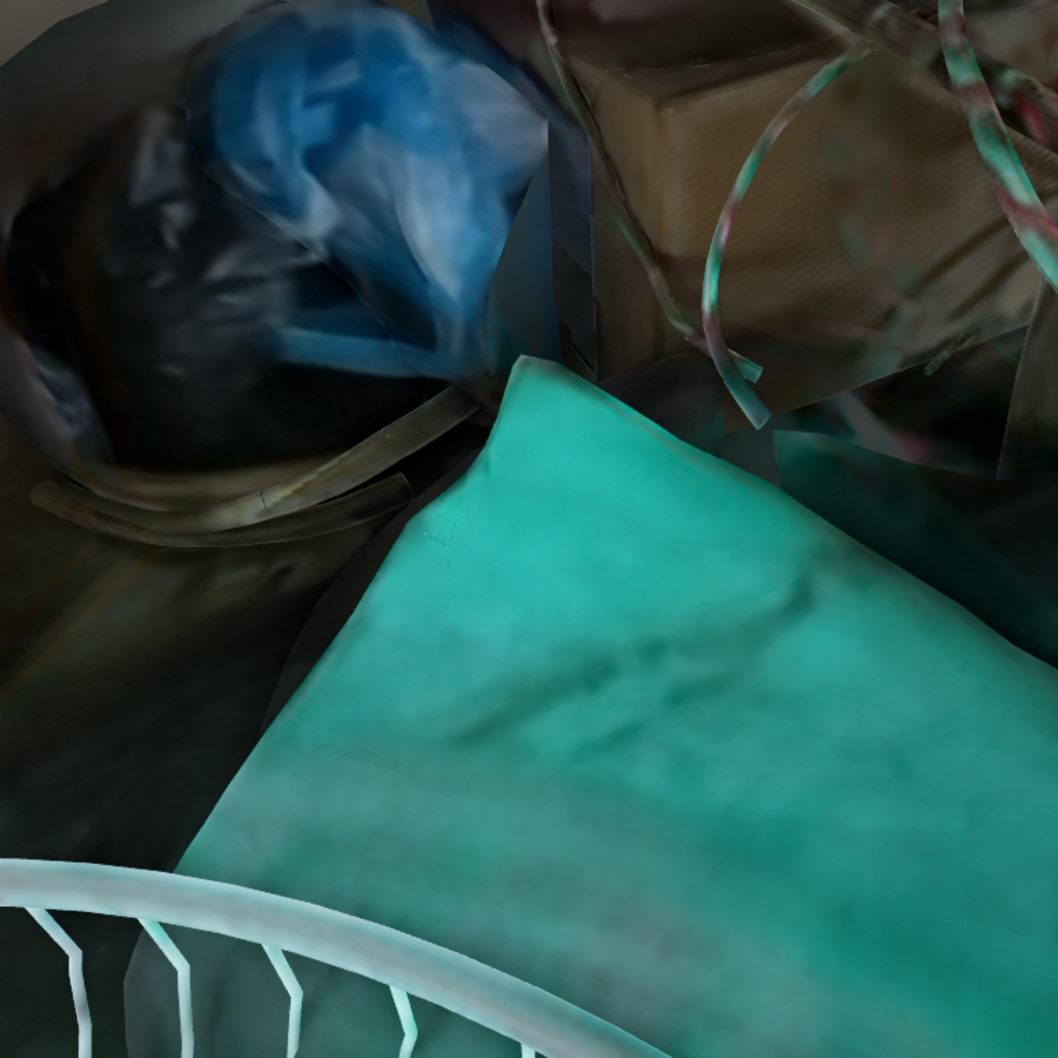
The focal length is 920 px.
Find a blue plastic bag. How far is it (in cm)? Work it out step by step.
Position in the image: (398, 121)
Edge pixels: (325, 263), (508, 83)
Span in the image = sqrt((508 - 325)**2 + (263 - 83)**2) = 257 px
Physical span ~ 7.1 cm
Depth = focal length * physical span / span in the image = 920 * 7.1 / 257 = 25.4 cm
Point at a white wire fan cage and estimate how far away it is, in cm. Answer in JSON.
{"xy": [117, 891], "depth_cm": 11.2}
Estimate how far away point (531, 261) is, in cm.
26.0
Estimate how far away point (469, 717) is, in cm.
14.5
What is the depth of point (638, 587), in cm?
14.0
